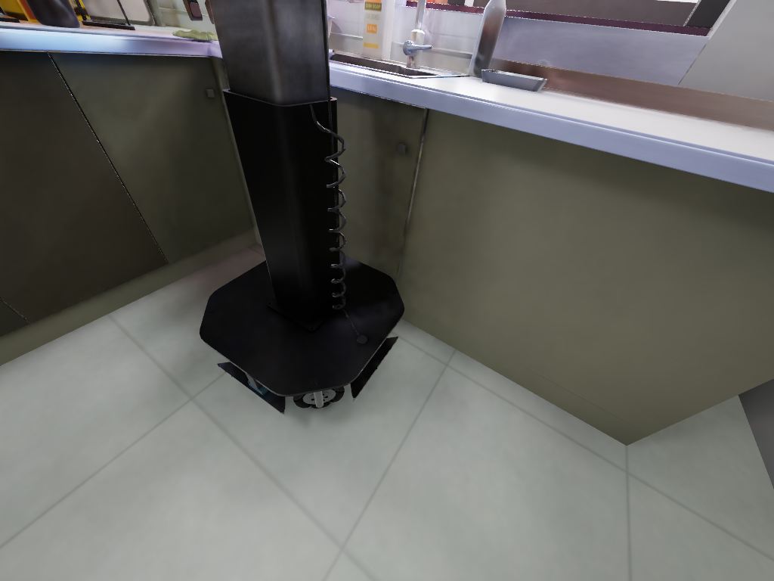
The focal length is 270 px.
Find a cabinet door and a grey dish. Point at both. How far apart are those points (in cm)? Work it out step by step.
Cabinet door: pixel (125, 97), depth: about 79.4 cm
Grey dish: pixel (527, 83), depth: about 78.9 cm
Gap in the image plane: about 118.4 cm
Depth gap = 79.4 - 78.9 = 0.5 cm
Straight-line distance = sqrt(gap in the image plane^2 + depth gap^2) = sqrt(118.4^2 + 0.5^2) = 118.4 cm
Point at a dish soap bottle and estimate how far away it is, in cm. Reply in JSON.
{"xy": [380, 23], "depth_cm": 100.9}
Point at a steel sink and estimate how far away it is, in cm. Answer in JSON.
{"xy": [351, 60], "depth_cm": 110.8}
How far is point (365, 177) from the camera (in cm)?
85.0
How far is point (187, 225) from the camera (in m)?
1.095
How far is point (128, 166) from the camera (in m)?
0.866
